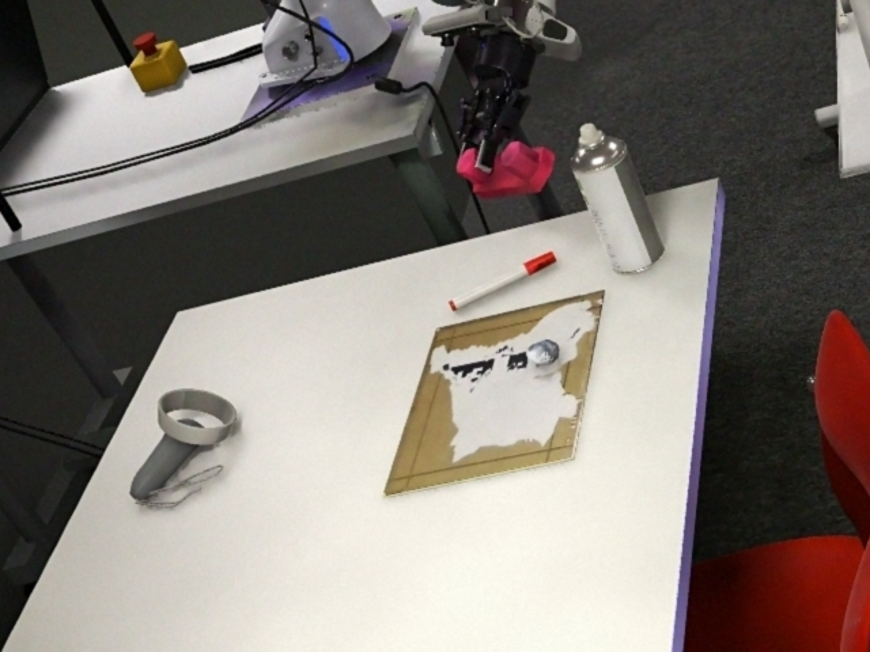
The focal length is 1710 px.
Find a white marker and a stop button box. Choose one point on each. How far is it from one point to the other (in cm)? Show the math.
White marker: at (484, 291), depth ≈ 200.7 cm
Stop button box: at (165, 69), depth ≈ 292.5 cm
Offset across the image ≈ 68.1 cm
Depth offset = 292.5 - 200.7 = 91.8 cm
Distance = √(offset across the image² + depth offset²) = √(68.1² + 91.8²) = 114.3 cm
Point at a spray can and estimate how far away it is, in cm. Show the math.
Position in the image: (638, 234)
Edge pixels: (584, 123), (645, 271)
Size in the image = √((645 - 584)² + (271 - 123)²) = 160 px
Physical size ≈ 18.5 cm
Distance from the camera = focal length × physical size / size in the image = 1710 × 18.5 / 160 = 197.7 cm
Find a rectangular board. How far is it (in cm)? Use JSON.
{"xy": [475, 402], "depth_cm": 183.9}
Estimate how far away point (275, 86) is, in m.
2.722
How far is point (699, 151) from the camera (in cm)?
365.1
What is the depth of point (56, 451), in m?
3.639
